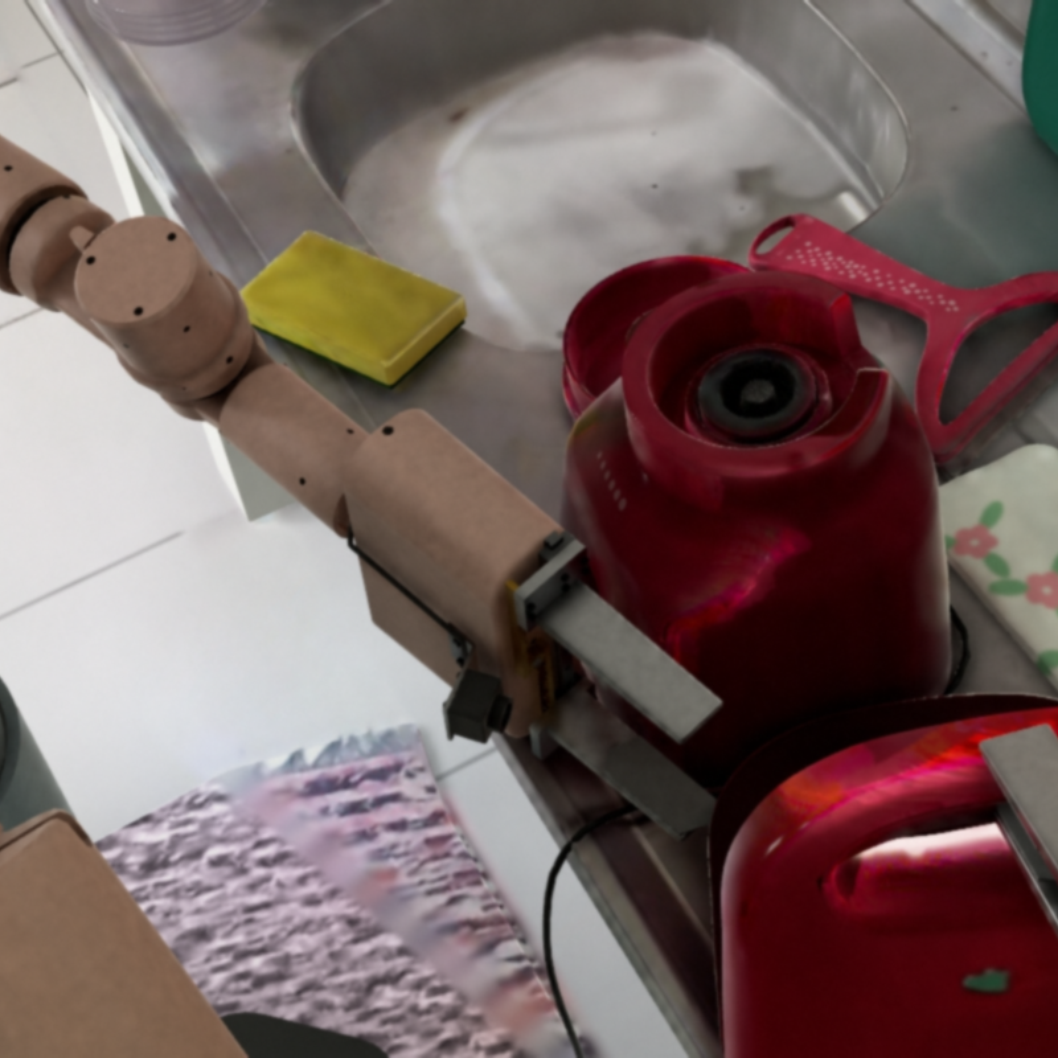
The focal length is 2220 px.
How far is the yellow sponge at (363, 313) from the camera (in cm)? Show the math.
True span: about 11.2 cm
Endpoints: (264, 269), (438, 347)
Apparent span = sqrt((438 - 264)^2 + (347 - 269)^2) = 191 px
Depth = focal length * true span / apparent span = 2220 * 11.2 / 191 = 130.2 cm
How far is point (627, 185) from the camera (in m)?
1.474
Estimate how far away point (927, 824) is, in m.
0.774
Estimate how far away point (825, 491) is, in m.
0.963
